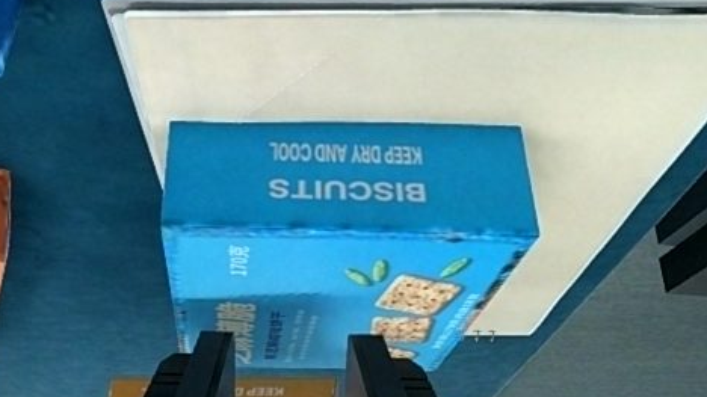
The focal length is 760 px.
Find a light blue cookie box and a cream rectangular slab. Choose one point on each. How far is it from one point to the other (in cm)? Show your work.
Light blue cookie box: at (440, 249), depth ~ 28.3 cm
Cream rectangular slab: at (579, 76), depth ~ 26.4 cm
Difference in the image plane ~ 7.4 cm
Depth difference = 28.3 - 26.4 = 1.9 cm
Straight-line distance = sqrt(difference in the image plane**2 + depth difference**2) = sqrt(7.4**2 + 1.9**2) = 7.6 cm
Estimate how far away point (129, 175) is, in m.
0.341
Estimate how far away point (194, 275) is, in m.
0.306
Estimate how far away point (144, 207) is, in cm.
36.7
